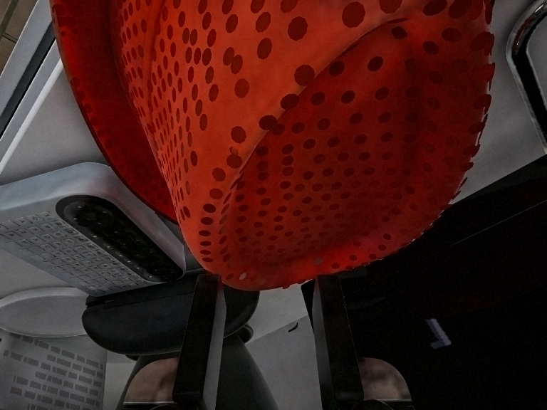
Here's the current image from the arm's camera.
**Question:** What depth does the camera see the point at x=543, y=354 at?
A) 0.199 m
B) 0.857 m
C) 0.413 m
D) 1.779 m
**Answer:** A) 0.199 m

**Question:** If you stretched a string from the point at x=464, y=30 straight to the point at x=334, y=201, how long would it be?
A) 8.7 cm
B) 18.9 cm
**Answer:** A) 8.7 cm

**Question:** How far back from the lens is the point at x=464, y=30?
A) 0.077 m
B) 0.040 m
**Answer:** A) 0.077 m

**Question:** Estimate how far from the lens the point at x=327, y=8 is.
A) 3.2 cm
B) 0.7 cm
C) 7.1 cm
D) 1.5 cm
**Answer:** C) 7.1 cm

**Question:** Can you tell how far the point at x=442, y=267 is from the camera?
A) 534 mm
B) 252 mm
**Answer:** B) 252 mm

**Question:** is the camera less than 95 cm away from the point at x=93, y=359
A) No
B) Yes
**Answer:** B) Yes

